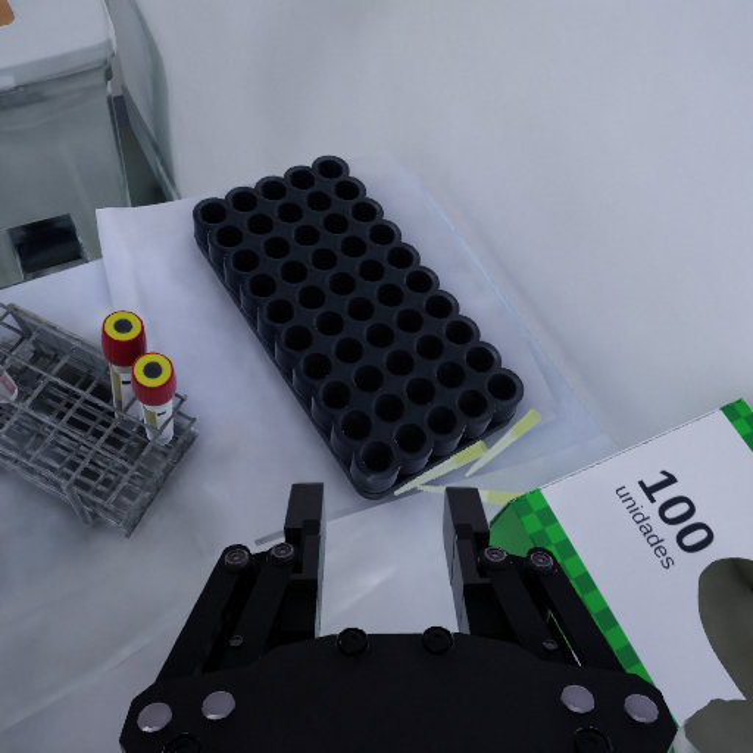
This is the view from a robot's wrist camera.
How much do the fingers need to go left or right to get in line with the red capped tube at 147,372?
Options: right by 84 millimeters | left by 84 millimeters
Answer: left by 84 millimeters
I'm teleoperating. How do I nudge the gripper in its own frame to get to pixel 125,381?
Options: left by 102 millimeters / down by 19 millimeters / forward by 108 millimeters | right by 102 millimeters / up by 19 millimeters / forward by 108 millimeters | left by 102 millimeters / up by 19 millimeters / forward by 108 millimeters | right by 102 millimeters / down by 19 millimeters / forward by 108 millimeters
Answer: left by 102 millimeters / down by 19 millimeters / forward by 108 millimeters
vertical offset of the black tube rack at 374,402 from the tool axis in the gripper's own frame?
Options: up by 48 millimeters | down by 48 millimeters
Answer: down by 48 millimeters
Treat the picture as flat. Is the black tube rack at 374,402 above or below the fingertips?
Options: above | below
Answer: above
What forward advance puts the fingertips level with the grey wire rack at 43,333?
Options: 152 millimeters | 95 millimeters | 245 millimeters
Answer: 152 millimeters
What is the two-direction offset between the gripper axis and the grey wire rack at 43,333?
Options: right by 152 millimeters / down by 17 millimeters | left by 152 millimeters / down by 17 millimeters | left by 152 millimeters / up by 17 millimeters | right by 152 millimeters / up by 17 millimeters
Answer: left by 152 millimeters / down by 17 millimeters
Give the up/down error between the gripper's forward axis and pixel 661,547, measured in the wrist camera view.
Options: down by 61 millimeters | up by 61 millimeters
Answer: down by 61 millimeters
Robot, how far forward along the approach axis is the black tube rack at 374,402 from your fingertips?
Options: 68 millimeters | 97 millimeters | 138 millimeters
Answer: 138 millimeters
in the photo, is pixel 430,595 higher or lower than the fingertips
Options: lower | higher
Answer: lower
